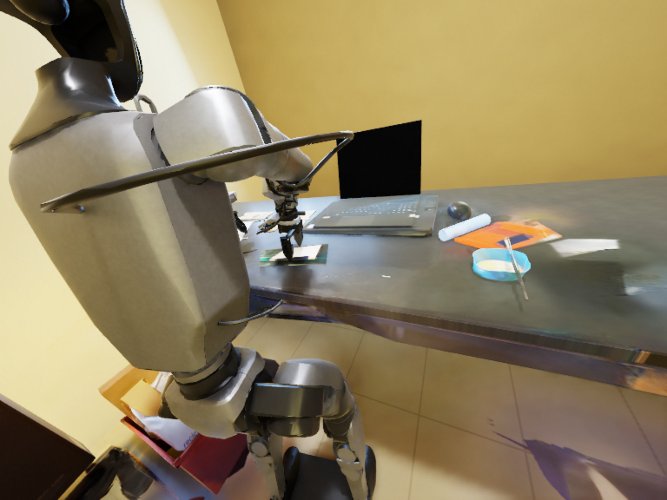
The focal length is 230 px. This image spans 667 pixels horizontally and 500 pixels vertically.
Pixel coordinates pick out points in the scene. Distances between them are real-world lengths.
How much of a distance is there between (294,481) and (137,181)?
1.059 meters

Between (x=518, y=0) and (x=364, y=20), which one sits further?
(x=364, y=20)

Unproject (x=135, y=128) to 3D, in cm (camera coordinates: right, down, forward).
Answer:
(-17.7, -10.9, 21.0)

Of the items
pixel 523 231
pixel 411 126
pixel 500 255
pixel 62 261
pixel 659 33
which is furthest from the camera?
pixel 659 33

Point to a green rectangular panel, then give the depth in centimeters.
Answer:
(265, 257), 72.8 centimeters

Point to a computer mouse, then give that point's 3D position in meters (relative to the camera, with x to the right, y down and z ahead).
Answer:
[462,212], at (0.382, -0.112, 0.693)

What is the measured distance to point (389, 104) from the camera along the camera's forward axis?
138.7 cm

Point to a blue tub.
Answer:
(495, 265)

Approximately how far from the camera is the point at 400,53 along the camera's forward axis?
1.248m

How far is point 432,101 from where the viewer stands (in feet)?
4.252

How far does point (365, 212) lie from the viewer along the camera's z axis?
82.4 cm

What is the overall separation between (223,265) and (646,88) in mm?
1755

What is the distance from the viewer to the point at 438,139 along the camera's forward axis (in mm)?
1377

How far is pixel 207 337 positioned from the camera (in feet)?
0.906

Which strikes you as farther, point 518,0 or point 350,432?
point 518,0

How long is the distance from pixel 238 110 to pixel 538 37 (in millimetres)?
1510

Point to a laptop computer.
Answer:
(359,161)

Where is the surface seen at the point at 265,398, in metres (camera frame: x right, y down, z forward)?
(-0.108, 0.237, 0.372)

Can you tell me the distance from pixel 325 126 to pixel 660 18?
1.484 metres

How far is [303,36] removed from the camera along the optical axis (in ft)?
4.551

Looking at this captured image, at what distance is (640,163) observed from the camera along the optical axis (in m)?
1.100
